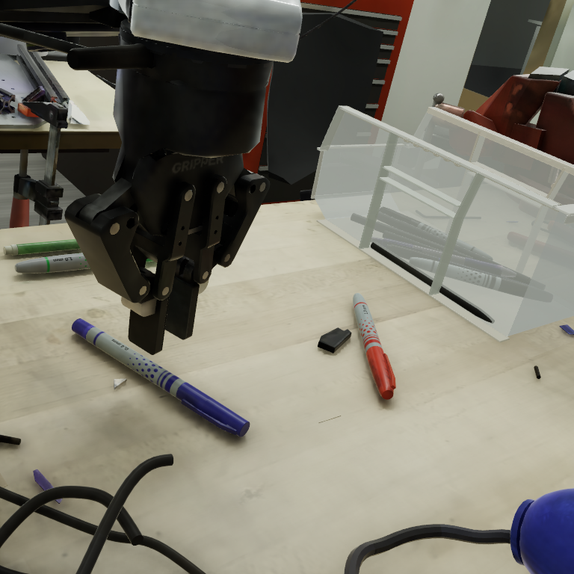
the translucent storage box at pixel [477, 242]–pixel [226, 453] distance (millimetres): 305
the marker at pixel [146, 364]-the translucent storage box at pixel [477, 242] closer to camera: marker
distance camera to pixel [149, 359] (millimetres): 435
